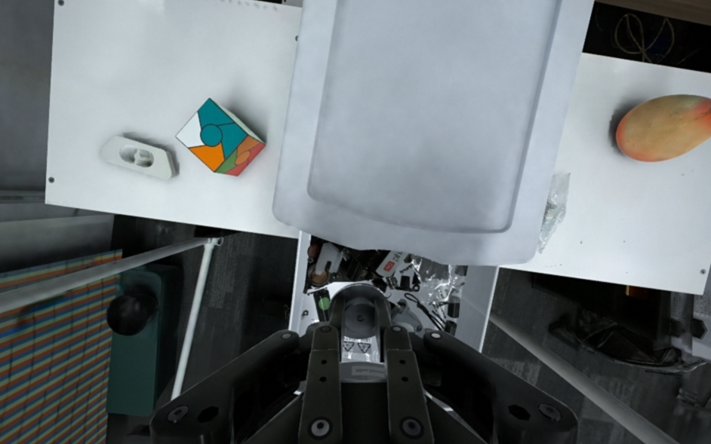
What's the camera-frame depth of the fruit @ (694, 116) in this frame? Maybe 259 mm.
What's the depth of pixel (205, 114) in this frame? Maybe 268 mm.
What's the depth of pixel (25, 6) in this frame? Maybe 728 mm.
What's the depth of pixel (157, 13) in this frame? Maybe 310 mm.
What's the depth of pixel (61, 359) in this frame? Maybe 826 mm.
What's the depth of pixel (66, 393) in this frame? Maybe 862 mm.
